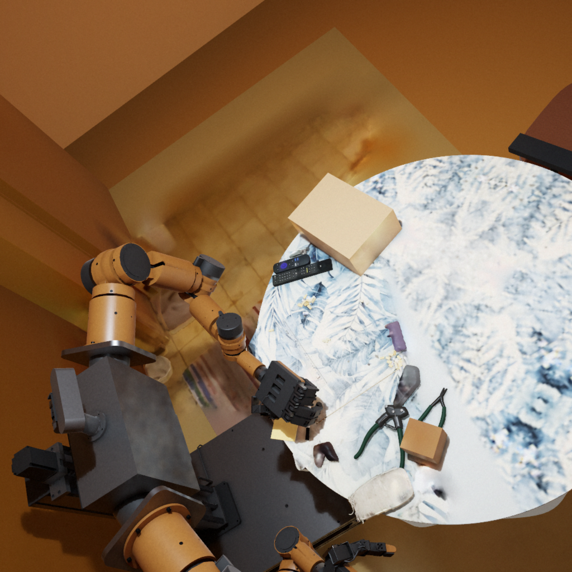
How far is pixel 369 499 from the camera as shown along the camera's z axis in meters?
1.517

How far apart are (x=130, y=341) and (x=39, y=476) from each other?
413mm

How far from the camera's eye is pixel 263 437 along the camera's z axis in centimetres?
217.2

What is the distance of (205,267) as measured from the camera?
184.8 cm

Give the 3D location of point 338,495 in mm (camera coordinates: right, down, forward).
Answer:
(185, 733, 1957)

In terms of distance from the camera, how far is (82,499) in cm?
127.1

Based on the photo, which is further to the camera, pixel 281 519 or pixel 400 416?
pixel 281 519

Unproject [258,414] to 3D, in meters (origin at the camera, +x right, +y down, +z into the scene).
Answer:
(-0.108, 0.511, 2.223)

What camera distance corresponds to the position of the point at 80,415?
1.186 m

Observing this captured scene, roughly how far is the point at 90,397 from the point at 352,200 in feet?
3.352

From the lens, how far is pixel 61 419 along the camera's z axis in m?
1.177

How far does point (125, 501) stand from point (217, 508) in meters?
0.822

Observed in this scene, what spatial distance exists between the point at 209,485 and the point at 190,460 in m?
0.683

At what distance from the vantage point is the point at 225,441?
223.0cm

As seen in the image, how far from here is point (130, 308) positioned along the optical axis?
1618 mm

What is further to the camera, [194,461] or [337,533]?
[194,461]

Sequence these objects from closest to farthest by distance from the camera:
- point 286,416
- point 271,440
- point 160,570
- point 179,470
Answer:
point 160,570 < point 179,470 < point 286,416 < point 271,440

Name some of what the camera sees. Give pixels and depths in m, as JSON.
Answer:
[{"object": "short black remote control", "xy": [302, 258], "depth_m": 1.976}, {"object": "brown cardboard box", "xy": [430, 441], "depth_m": 1.471}, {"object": "off-white cloth", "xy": [391, 481], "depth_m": 1.515}, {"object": "long black remote control", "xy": [289, 277], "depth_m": 1.968}]
